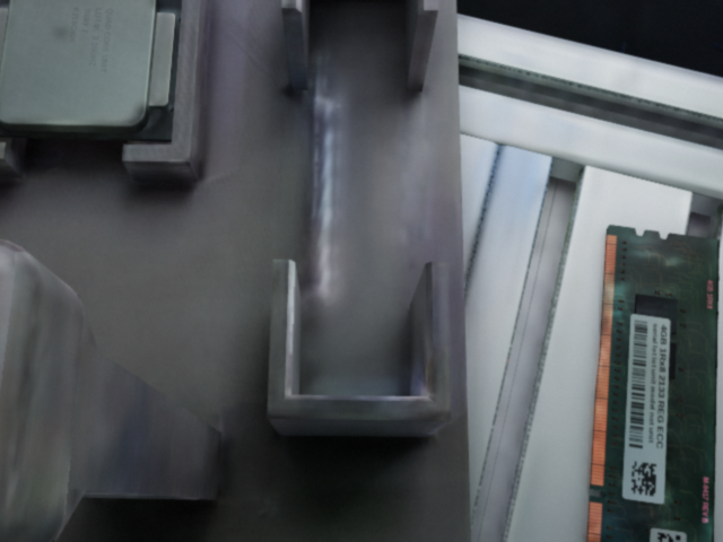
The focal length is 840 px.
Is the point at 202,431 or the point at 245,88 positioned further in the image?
the point at 245,88

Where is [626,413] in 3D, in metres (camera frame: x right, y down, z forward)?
(0.068, 0.037, 0.217)

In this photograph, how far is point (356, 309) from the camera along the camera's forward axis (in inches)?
8.58

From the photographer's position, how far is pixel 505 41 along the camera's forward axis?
250 millimetres

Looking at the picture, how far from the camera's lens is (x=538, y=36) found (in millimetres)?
250

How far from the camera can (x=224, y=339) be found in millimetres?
215

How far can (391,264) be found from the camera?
0.727ft

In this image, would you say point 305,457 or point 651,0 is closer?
point 305,457

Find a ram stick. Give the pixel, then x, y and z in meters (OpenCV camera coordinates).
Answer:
[664, 297], at (0.081, 0.007, 0.227)

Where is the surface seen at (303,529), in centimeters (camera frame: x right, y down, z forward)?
(-1.4, 6.2, 20.3)

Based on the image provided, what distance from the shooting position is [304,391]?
0.212 meters

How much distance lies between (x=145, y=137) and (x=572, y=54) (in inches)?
4.95

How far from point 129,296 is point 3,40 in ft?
0.247

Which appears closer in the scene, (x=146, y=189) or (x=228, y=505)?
(x=228, y=505)

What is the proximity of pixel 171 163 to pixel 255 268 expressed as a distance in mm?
35

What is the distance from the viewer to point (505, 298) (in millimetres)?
228

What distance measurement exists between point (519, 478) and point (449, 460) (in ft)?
0.069

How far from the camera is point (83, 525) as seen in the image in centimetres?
20.2
